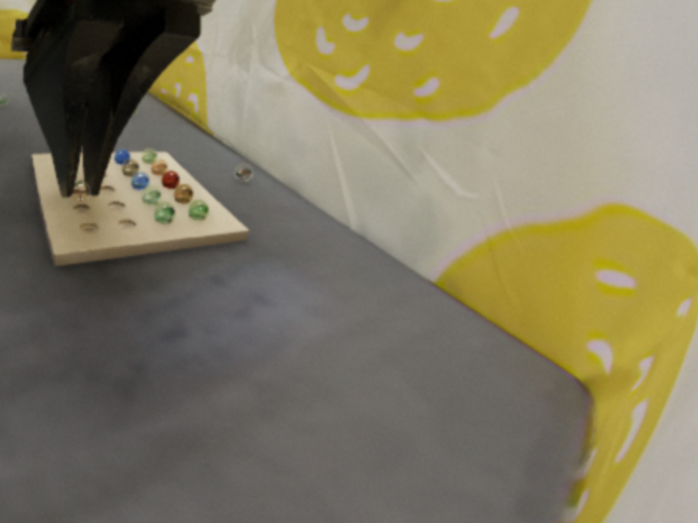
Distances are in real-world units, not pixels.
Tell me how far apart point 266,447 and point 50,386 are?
0.273 feet

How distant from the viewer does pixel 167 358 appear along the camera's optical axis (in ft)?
0.502

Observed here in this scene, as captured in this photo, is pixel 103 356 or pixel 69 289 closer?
pixel 103 356

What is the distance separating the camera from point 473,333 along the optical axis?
9.63 inches

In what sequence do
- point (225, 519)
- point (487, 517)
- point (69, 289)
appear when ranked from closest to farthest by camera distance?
point (225, 519) < point (487, 517) < point (69, 289)

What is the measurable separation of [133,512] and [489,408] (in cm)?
16.2

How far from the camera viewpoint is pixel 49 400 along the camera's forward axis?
0.111m

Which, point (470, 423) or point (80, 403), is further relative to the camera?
point (470, 423)

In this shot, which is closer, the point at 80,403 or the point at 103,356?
the point at 80,403

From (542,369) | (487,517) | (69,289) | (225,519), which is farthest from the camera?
(542,369)

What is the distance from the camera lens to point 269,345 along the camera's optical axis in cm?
18.2

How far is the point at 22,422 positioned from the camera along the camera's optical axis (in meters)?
0.099

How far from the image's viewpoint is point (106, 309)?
0.528 feet

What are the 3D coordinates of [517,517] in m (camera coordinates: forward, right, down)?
(0.129, 0.065, 0.104)

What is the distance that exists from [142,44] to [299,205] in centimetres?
20.2

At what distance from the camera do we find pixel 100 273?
0.179 meters

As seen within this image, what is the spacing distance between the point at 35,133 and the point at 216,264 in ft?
0.842

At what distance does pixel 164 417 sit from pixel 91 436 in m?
0.028

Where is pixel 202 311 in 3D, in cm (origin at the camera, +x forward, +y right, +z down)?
(18.6, -7.1, 2.5)

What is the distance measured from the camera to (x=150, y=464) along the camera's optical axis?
111mm

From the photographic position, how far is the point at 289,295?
22.2 cm

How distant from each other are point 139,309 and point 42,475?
0.305 feet

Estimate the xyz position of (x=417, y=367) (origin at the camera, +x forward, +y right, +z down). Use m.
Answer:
(0.200, 0.035, 0.055)
